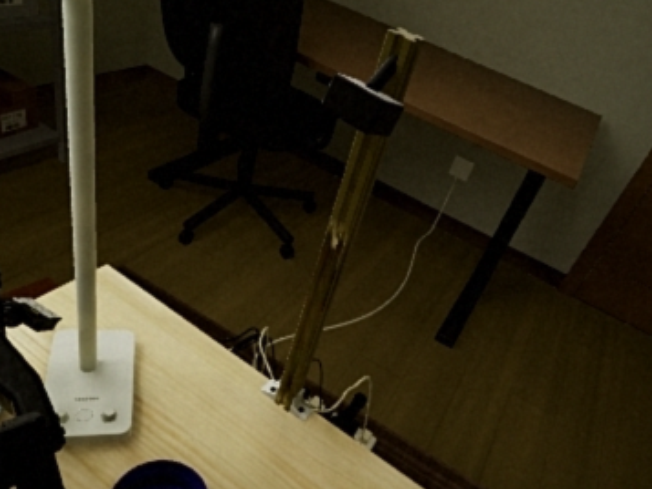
In terms of distance from the camera, does the point at column 234, row 62 exceed the point at column 44, row 402? True or false? true
Given 310 cm, is the point at column 346, row 53 nearer the camera than that? True or false? true
What's the depth to the point at column 108, row 427 (centimeters)? 50.0 cm.
